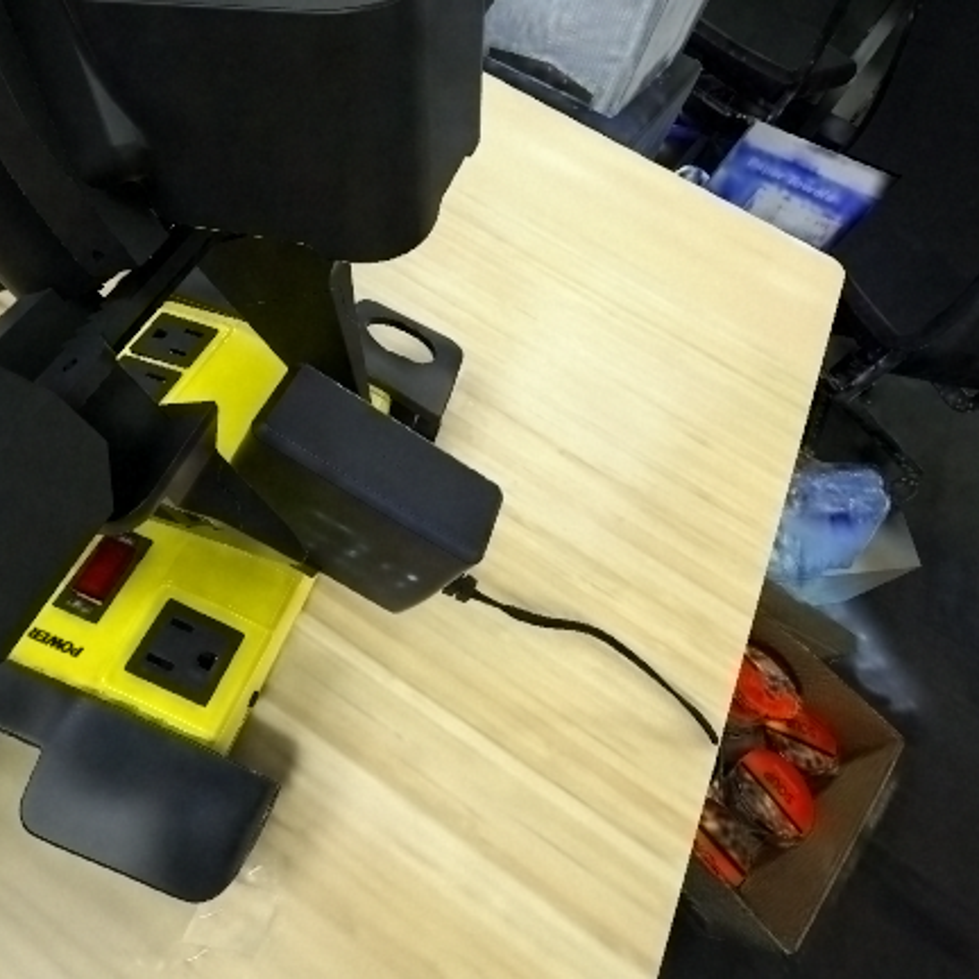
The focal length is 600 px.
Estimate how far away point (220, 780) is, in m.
0.180
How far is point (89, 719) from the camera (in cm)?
17.4
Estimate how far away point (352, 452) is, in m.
0.164
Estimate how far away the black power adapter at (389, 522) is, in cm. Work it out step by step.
True size ≈ 7.2 cm
Edges: (247, 432), (467, 571)
Apparent size = √((467 − 247)² + (571 − 432)²) = 260 px
Distance = focal length × true size ÷ apparent size = 600 × 7.2 ÷ 260 = 16.6 cm
